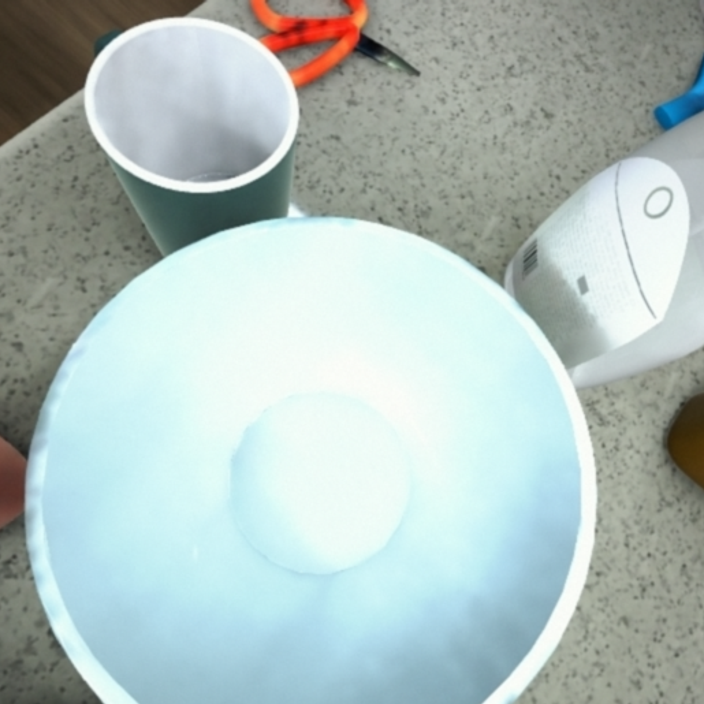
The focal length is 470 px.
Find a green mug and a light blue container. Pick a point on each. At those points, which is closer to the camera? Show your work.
Green mug: at (182, 164), depth ≈ 29.1 cm
Light blue container: at (213, 484), depth ≈ 22.1 cm
Comparison: 22.1 < 29.1
Closer to the camera: light blue container
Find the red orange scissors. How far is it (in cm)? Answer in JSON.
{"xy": [316, 69], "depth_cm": 33.5}
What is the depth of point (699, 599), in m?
0.31
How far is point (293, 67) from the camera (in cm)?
34.2
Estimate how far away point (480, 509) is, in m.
0.21
